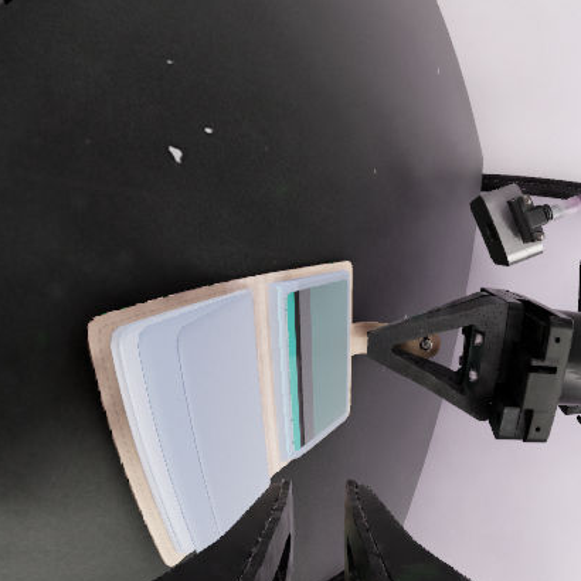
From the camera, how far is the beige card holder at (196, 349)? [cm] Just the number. 9
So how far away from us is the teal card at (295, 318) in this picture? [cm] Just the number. 16
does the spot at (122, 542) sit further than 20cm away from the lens no
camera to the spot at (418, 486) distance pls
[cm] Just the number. 50
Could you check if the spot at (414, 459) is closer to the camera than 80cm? yes
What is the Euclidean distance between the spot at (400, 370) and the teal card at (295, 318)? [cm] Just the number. 7
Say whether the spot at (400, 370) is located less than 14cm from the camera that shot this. no
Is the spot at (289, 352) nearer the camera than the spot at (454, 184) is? yes
